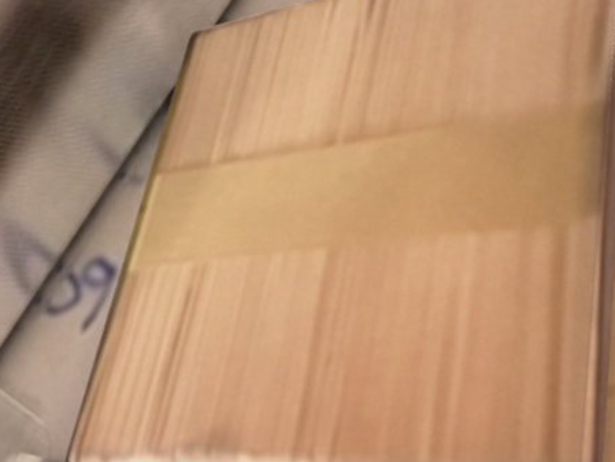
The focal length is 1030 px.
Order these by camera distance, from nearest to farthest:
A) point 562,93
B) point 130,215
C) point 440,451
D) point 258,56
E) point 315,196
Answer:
point 440,451 < point 562,93 < point 315,196 < point 258,56 < point 130,215

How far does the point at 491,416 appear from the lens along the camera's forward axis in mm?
161

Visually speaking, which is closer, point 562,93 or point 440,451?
point 440,451

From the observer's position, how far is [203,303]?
0.209 meters

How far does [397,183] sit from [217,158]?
50 millimetres

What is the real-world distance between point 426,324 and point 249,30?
0.326ft

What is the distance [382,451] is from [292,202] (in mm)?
60

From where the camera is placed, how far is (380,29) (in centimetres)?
22.1

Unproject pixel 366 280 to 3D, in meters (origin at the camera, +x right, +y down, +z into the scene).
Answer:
(0.011, 0.009, 0.189)

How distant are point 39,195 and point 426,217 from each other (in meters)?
0.113

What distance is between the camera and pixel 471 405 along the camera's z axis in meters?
0.164

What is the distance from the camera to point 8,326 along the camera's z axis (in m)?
0.264

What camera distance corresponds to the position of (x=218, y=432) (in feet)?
0.624

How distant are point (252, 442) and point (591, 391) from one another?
0.203ft

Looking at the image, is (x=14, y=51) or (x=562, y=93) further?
(x=14, y=51)

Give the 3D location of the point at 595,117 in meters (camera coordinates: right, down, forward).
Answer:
(0.050, -0.020, 0.179)

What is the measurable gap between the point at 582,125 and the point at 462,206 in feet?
0.082

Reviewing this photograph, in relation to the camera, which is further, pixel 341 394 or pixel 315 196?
pixel 315 196

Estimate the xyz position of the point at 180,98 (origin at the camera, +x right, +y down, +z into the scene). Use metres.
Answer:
(-0.030, -0.031, 0.247)

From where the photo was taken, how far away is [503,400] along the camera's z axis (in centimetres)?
16.1

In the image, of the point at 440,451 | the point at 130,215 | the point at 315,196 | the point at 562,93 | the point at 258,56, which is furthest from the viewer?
the point at 130,215

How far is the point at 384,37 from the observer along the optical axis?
219 millimetres

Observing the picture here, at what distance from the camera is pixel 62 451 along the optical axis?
238mm
